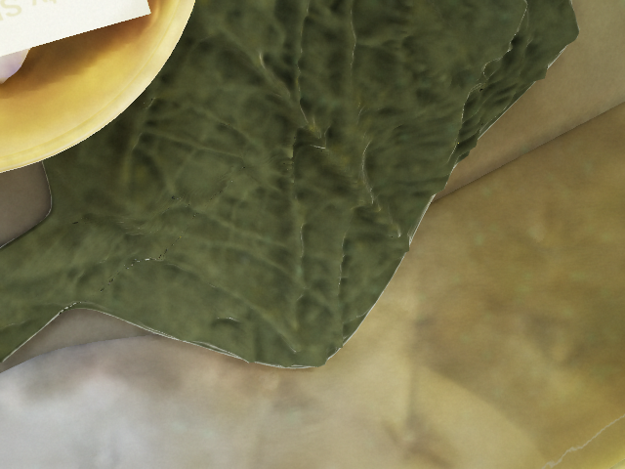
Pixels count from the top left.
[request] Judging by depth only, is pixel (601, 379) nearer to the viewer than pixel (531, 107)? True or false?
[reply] true
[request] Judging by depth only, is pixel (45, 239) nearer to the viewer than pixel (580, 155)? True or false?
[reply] true
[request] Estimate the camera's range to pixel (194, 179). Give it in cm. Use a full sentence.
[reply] Measured from the camera, pixel (194, 179) is 56.1 cm away.
